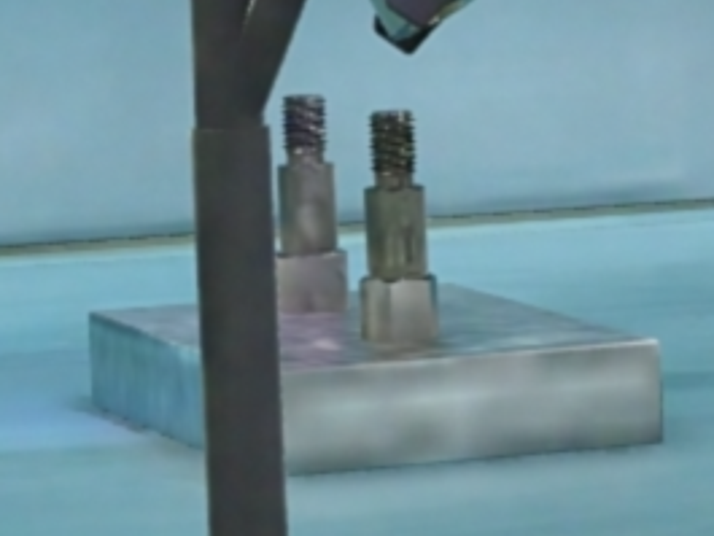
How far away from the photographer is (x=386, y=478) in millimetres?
1267

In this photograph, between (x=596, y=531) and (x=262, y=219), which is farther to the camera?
(x=596, y=531)

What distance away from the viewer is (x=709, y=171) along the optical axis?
186.2 centimetres

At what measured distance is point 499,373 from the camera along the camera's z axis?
1.285m

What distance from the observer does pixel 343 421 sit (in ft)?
4.177

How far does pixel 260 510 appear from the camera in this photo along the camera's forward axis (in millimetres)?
1054

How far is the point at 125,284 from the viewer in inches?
67.10

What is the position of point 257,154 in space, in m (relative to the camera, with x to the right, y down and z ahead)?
(-0.019, -0.022, 1.048)

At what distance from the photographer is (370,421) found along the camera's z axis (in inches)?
50.21

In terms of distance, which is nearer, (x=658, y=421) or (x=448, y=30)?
(x=658, y=421)

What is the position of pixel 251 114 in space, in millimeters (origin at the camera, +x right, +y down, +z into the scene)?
(-20, -30, 1047)

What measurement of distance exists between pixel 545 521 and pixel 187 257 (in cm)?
59.5

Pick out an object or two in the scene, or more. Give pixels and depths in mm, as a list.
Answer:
- metal base plate (402,386): 1277 mm

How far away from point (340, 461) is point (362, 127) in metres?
0.572

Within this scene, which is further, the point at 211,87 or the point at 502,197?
the point at 502,197

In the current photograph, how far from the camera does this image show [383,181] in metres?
1.316

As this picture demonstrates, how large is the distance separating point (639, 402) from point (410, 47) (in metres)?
0.115

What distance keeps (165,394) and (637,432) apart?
123 mm
